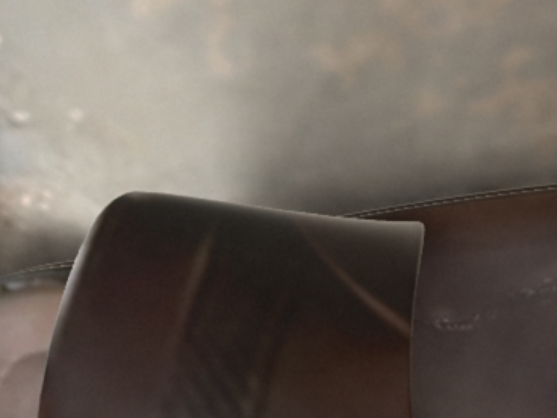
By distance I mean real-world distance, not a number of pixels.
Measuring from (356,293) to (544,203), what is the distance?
6.0cm

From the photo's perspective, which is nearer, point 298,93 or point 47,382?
point 47,382

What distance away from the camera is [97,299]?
0.095m

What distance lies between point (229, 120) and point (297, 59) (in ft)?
0.077

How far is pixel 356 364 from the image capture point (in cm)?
8.9

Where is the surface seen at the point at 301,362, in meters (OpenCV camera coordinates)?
(0.003, 0.022, 0.089)

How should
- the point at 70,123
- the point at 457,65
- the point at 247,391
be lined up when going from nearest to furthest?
1. the point at 247,391
2. the point at 457,65
3. the point at 70,123

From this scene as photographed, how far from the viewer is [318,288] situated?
0.095 meters

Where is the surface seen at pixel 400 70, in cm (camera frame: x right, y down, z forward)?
(2.6, -2.9, 13.1)

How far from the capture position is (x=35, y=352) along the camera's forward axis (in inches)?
6.63

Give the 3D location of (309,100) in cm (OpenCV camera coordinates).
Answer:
(0.7, -2.5, 13.9)

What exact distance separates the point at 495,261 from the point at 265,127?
6.0cm

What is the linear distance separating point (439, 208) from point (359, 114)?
0.091 feet

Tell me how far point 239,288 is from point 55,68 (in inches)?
3.14

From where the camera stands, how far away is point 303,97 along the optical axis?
13.9 cm

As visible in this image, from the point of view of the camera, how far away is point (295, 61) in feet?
0.434

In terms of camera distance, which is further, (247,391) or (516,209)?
(516,209)

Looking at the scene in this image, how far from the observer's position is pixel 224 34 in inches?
5.10

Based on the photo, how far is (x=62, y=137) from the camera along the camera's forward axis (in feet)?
0.509

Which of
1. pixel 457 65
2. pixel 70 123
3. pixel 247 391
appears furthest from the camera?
pixel 70 123

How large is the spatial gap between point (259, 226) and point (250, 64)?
4.7cm

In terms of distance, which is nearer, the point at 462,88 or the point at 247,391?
the point at 247,391

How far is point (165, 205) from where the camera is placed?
103mm
